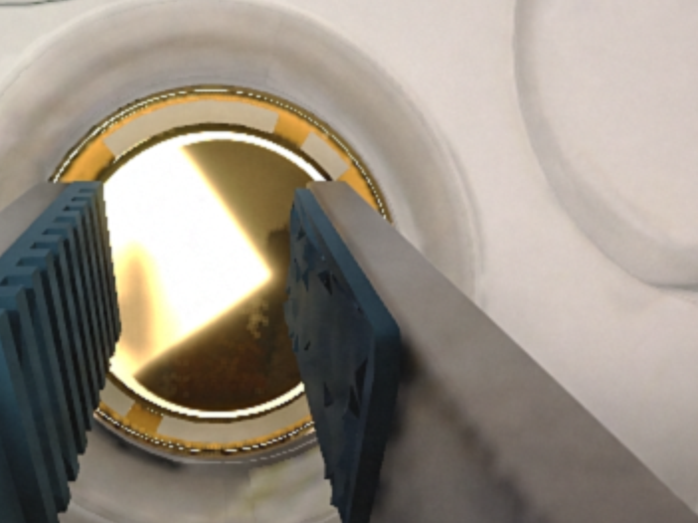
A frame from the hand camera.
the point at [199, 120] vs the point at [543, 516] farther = The point at [199, 120]
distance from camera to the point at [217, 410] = 9.2 cm
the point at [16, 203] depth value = 5.5 cm
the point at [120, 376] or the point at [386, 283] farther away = The point at [120, 376]
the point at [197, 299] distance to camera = 9.2 cm
